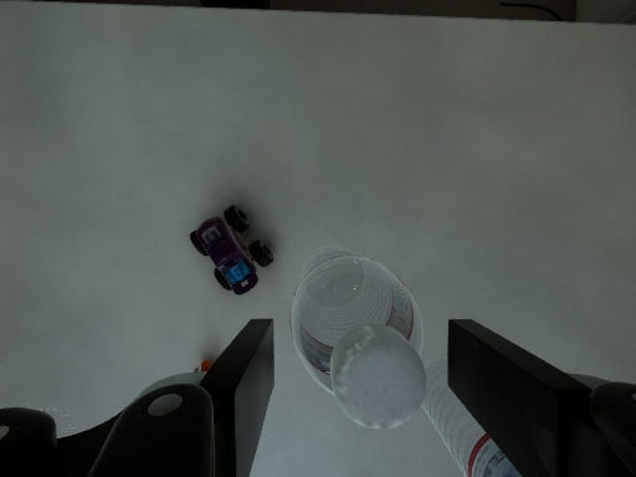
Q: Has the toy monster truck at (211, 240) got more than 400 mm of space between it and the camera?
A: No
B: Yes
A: A
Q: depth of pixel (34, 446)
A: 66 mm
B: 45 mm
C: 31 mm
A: C
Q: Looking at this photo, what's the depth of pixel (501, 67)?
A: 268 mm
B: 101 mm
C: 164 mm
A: A
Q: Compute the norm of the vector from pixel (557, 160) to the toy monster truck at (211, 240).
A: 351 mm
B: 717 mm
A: A
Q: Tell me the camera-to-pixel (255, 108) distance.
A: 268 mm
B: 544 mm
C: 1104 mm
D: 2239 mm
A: A
